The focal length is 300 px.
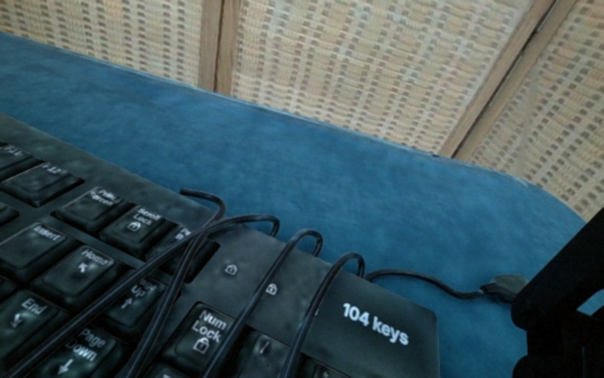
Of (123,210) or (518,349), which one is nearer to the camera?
(123,210)

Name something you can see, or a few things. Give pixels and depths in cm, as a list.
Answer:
- black keyboard cable (499,287): 16.1 cm

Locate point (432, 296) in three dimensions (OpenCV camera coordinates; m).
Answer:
(0.067, 0.055, 0.154)

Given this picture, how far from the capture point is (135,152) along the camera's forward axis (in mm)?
180

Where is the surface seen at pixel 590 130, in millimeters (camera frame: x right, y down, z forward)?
(384, -77, 402)

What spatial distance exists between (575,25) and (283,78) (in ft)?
1.47

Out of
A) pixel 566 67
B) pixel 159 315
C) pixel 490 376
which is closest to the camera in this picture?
pixel 159 315

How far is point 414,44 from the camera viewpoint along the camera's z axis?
51.1cm

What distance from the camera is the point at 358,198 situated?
20.6 cm

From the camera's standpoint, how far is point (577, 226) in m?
0.27

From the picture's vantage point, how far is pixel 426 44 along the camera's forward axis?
1.676ft

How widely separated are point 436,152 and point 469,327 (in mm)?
545

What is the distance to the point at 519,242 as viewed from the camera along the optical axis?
21.8 centimetres

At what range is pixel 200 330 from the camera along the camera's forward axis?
0.09 meters

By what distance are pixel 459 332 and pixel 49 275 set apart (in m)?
0.16

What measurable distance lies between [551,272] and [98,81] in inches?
11.58

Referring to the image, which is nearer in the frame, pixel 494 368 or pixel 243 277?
pixel 243 277

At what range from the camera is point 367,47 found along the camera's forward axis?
0.52 m
